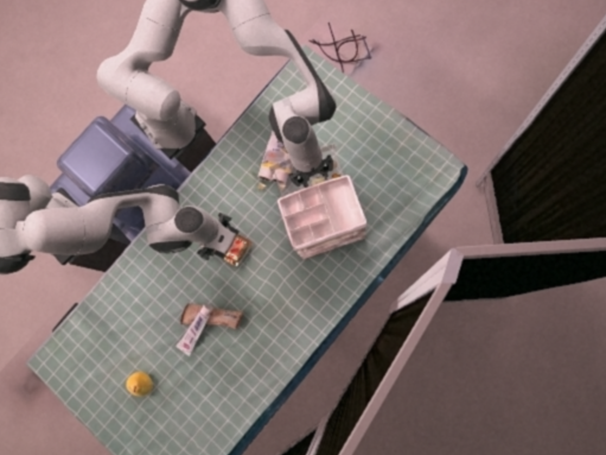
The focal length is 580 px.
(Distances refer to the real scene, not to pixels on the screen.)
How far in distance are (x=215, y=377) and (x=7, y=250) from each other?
0.784m

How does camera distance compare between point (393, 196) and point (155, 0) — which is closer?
point (155, 0)

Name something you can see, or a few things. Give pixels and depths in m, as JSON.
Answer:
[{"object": "folding screen", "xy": [580, 208], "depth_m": 1.484}, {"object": "brown snack packet", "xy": [221, 316], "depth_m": 1.802}, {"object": "white toothpaste tube", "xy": [193, 336], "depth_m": 1.804}]

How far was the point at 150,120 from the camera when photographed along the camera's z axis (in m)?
1.696

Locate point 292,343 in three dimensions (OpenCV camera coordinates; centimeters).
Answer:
(-3.4, 36.1, 180.3)

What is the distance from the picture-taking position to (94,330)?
1.873 m

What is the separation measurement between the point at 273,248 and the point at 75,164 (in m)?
0.739

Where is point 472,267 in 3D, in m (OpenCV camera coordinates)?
(0.287, 0.068, 0.990)

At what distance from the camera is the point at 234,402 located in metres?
1.789

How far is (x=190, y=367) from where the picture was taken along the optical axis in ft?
5.966

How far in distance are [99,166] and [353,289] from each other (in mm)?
943

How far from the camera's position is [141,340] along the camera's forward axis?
185.3cm

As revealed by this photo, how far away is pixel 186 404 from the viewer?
5.915 feet

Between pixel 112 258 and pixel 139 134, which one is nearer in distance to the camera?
pixel 112 258

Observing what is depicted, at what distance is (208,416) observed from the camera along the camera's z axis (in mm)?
1789

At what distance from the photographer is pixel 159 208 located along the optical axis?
4.932ft

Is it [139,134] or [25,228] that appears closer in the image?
[25,228]

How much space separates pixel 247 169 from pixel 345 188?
397 millimetres
